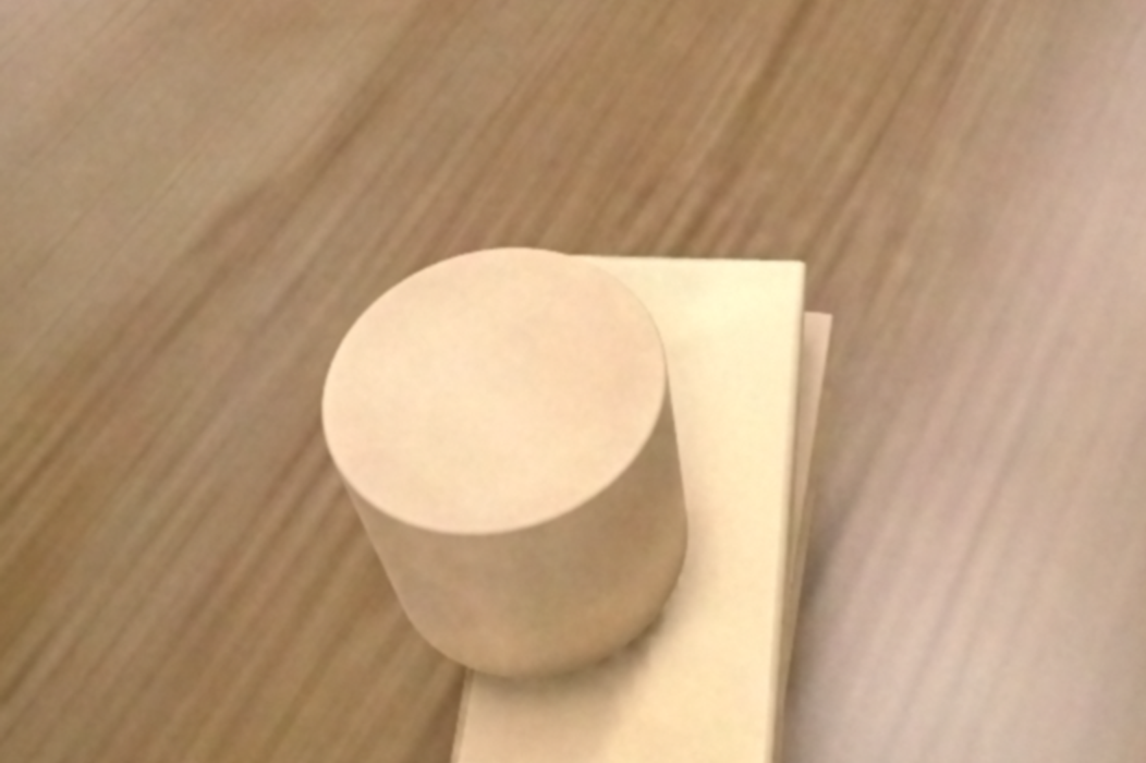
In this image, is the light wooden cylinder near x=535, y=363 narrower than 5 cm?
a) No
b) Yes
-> b) Yes
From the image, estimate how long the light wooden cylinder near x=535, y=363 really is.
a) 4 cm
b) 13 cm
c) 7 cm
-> a) 4 cm
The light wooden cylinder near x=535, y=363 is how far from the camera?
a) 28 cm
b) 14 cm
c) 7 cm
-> b) 14 cm
